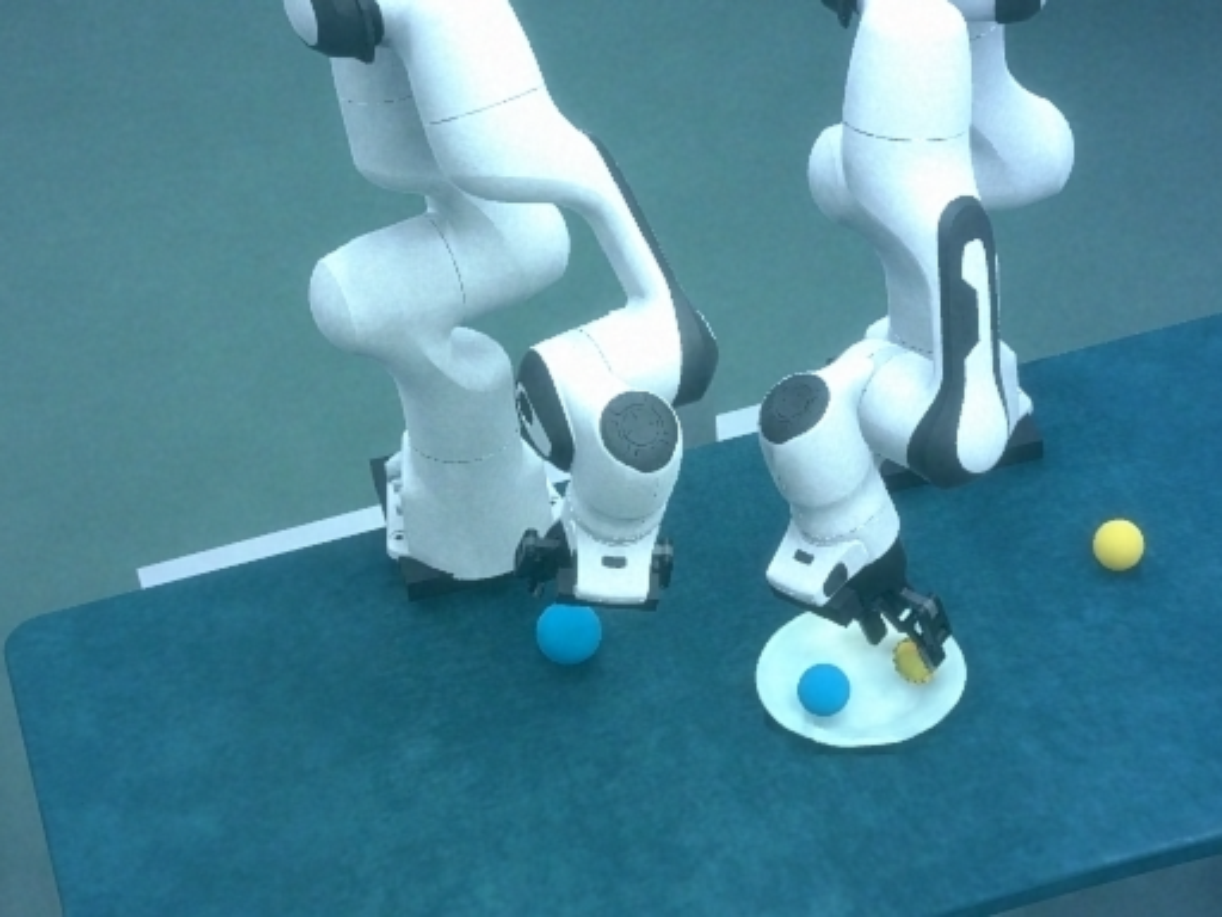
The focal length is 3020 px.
Q: how far is it the small blue ball at pixel (826,688) to the yellow ball at pixel (1120,545)
I need it in meters. No need to be exact. Digits only.
A: 0.3
Q: How about the small blue ball at pixel (826,688), does it exceed 0.03 metres across?
A: yes
Q: How far is the large blue ball at pixel (581,641) from where the picture was taken (meters)? No need to be exact. Digits only.
A: 2.9
Q: Tell me if the yellow ball at pixel (1120,545) is wider than 0.08 metres.
A: no
